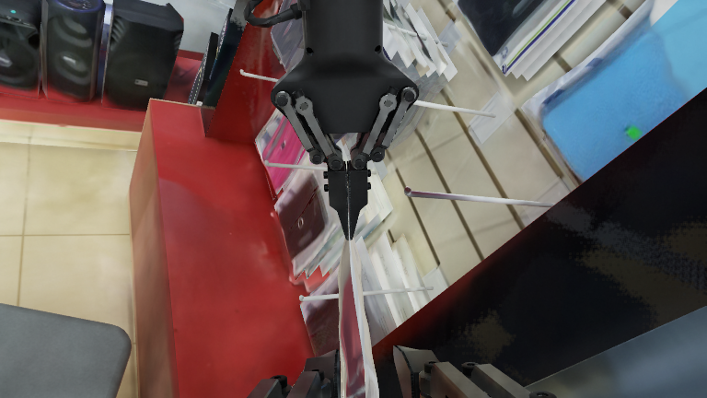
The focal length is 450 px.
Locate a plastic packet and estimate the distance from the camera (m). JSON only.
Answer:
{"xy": [354, 384], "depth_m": 0.248}

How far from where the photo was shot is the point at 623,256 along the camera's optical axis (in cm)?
33.7

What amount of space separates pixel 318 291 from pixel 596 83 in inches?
26.99

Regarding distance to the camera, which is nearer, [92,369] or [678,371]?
[678,371]

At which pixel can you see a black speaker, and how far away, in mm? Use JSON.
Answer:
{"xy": [132, 67], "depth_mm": 1517}

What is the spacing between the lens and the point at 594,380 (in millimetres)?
549

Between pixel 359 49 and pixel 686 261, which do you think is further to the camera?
pixel 686 261

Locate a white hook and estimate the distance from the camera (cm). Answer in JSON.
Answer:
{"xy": [550, 198], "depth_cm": 66.9}

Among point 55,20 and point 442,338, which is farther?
point 55,20

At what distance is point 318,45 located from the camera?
258 mm

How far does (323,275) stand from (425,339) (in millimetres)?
634

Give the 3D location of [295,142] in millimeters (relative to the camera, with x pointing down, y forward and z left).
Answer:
(-144, 1134, 146)

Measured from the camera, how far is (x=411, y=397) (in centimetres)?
16.6

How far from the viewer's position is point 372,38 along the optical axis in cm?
25.9

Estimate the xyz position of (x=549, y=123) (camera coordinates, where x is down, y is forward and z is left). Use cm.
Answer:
(-10.3, 61.6, -27.0)

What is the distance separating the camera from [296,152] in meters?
1.14

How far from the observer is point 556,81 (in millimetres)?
616

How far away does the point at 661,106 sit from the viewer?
50.9cm

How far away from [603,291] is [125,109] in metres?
1.72

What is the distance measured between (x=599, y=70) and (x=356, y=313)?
0.49 m
